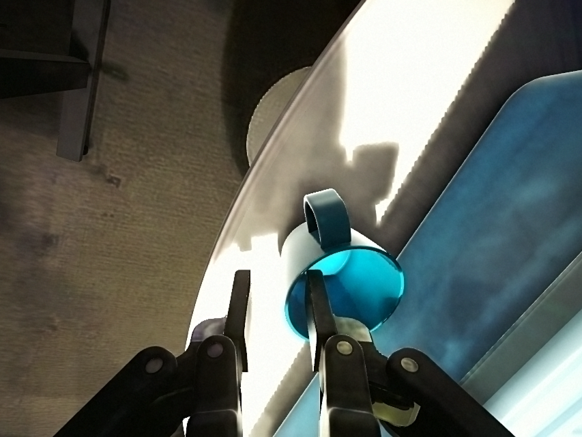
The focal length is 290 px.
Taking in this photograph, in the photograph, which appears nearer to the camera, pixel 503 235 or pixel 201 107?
pixel 503 235

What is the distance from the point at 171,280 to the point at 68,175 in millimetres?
625

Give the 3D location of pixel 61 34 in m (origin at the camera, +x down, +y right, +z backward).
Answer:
(-0.580, -0.725, -0.874)

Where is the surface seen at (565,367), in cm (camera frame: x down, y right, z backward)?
(4.2, 7.7, -8.8)

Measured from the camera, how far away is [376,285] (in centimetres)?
15.8

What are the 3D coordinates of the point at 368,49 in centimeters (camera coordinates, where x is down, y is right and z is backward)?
(-7.5, 3.4, -13.1)

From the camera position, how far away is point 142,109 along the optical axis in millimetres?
1022

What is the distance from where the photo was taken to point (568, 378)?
3.51 inches

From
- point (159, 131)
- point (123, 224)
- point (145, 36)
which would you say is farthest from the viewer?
point (123, 224)

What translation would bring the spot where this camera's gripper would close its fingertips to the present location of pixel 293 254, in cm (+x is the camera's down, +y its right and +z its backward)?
(-1.4, 0.6, -0.3)

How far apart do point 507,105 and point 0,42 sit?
131.7cm

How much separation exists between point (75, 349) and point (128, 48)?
4.733ft

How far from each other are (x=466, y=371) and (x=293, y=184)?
0.108m

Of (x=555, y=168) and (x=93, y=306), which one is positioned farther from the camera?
(x=93, y=306)

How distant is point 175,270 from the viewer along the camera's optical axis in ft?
4.438

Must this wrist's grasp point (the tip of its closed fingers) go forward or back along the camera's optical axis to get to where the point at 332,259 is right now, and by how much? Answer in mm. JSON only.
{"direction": "forward", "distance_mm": 39}

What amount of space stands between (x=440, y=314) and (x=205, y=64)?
111.3cm

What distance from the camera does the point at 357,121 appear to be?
0.145 m

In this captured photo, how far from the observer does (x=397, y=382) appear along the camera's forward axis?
85 millimetres

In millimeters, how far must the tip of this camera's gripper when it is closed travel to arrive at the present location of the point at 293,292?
29

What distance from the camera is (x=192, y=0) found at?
92.0 cm

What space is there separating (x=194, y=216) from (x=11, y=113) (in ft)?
2.312

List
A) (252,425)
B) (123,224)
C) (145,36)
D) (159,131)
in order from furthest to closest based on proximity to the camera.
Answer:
(123,224)
(159,131)
(145,36)
(252,425)

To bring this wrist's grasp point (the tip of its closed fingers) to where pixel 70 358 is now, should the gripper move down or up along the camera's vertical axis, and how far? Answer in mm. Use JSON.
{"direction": "down", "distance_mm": 692}

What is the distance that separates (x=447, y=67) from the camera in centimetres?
14.4

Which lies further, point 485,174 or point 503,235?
point 485,174

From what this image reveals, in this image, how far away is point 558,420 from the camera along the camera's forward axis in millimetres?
99
